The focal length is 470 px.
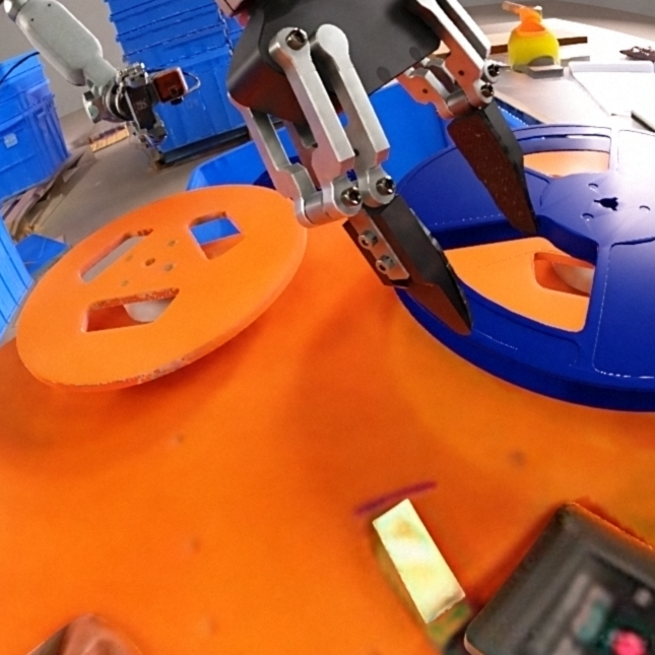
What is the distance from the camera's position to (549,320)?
24.2 centimetres

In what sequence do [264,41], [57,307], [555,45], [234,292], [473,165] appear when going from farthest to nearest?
[555,45] → [57,307] → [234,292] → [473,165] → [264,41]

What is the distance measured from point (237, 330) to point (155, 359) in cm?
5.7

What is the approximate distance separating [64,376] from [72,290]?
11.9 cm

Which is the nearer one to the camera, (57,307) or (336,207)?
(336,207)

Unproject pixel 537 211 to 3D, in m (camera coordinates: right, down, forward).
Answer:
(0.142, -0.076, 0.289)

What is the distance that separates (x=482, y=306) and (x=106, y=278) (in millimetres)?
315

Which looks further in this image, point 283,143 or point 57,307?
point 283,143

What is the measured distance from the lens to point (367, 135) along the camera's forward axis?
121 mm

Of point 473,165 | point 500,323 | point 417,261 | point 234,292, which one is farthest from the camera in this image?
point 234,292

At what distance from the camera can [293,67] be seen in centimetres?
10.8

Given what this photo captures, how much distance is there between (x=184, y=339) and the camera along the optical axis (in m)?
0.30

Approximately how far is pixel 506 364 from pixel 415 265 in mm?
112

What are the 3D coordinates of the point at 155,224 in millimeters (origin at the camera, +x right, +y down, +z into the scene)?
(-173, -100, 443)

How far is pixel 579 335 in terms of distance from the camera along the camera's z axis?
20.6 centimetres

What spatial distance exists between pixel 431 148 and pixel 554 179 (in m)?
0.76

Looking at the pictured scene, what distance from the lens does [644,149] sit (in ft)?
1.07

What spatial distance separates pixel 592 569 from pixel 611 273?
160 mm

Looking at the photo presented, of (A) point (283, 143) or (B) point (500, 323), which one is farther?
(A) point (283, 143)

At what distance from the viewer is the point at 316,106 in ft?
0.36

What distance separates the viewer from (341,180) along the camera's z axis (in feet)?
0.41

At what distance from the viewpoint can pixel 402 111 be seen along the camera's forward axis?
3.090 feet

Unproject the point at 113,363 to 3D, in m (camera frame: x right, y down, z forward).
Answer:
(-0.144, 0.027, 0.296)
